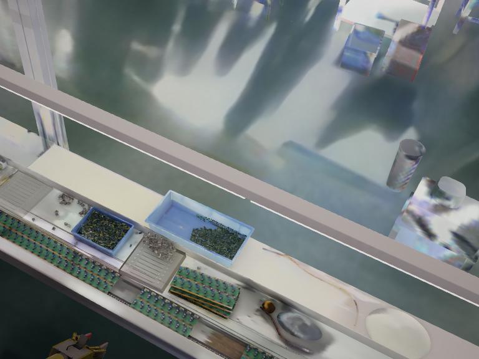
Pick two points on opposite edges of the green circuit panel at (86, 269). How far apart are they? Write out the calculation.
Actual span ≈ 8.8 cm
Edge pixels: (81, 281), (92, 260)
Span in the image = √((92 - 81)² + (281 - 260)²) = 24 px
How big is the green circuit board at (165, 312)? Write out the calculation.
Actual span ≈ 24.5 cm
Edge pixels: (136, 296), (193, 327)
Span in the image = √((193 - 136)² + (327 - 296)²) = 65 px
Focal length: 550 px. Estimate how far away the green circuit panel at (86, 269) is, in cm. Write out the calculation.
Distance = focal length · actual span / span in the image = 550 · 8.8 / 24 = 201.7 cm
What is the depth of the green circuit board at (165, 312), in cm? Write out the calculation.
Distance = focal length · actual span / span in the image = 550 · 24.5 / 65 = 207.3 cm
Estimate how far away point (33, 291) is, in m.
2.818
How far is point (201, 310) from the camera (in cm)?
200.7
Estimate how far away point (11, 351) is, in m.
2.599
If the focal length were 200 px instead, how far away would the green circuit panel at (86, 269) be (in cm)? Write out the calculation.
Distance = focal length · actual span / span in the image = 200 · 8.8 / 24 = 73.3 cm
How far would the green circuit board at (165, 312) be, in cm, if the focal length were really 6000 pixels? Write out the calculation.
Distance = focal length · actual span / span in the image = 6000 · 24.5 / 65 = 2261.5 cm
